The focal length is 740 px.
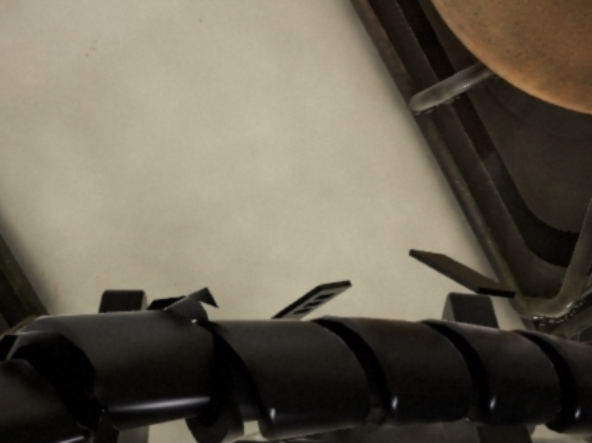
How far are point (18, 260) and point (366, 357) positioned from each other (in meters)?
0.260

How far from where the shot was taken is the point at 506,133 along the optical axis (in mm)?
342

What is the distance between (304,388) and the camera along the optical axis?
0.197 feet

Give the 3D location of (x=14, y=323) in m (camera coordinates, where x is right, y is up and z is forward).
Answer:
(-0.121, -0.044, 0.317)

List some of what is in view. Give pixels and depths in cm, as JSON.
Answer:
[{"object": "burner grate", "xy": [394, 65], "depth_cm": 30.6}]

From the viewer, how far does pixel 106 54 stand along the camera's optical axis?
295 millimetres

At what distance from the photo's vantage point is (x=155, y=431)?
306 millimetres

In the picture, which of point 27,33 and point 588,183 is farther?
point 588,183

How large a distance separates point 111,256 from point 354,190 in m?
0.104

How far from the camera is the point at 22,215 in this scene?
0.295 meters

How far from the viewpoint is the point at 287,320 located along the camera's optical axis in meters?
0.065

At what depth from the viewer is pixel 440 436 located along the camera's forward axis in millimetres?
201

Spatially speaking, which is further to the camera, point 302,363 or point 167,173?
point 167,173

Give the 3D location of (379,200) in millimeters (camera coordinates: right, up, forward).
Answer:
(35, 9, 313)

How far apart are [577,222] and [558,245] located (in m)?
0.015

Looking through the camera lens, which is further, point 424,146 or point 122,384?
point 424,146

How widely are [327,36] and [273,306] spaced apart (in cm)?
11.4

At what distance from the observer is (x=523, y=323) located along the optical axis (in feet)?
1.094
